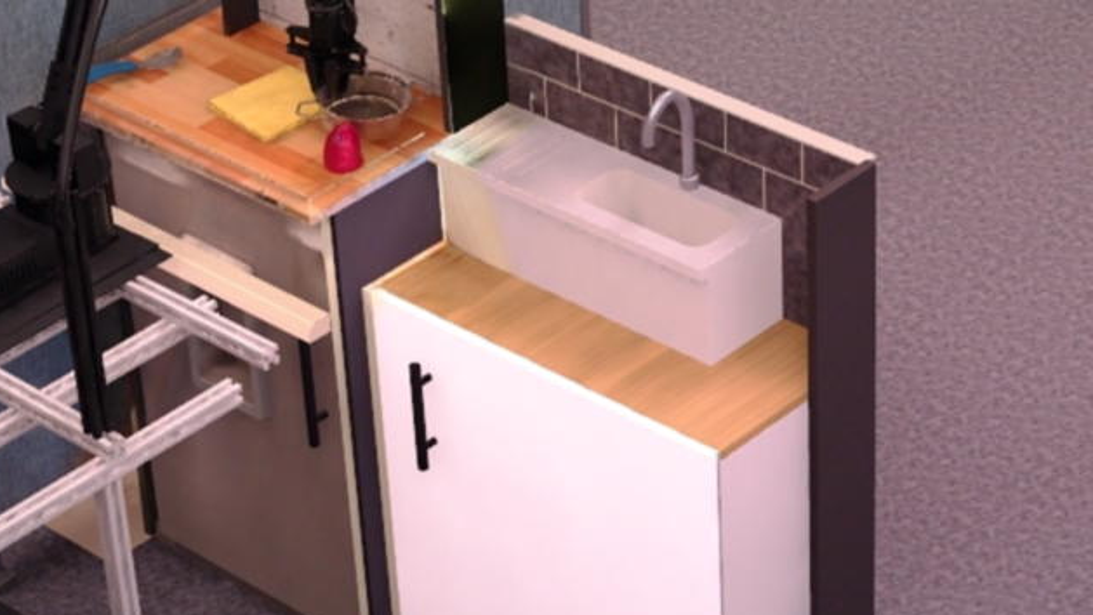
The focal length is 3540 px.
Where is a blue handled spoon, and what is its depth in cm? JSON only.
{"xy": [157, 58], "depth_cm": 382.4}
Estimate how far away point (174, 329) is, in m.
3.42
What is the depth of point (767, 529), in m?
3.47
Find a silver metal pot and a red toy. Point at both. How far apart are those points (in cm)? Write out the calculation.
Silver metal pot: pixel (372, 105), depth ≈ 370.4 cm
Red toy: pixel (336, 158), depth ≈ 359.4 cm
Gap across the image ≈ 7.2 cm
Depth gap = 370.4 - 359.4 = 11.0 cm
Distance = √(gap across the image² + depth gap²) = √(7.2² + 11.0²) = 13.1 cm
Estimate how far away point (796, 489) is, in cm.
348.5
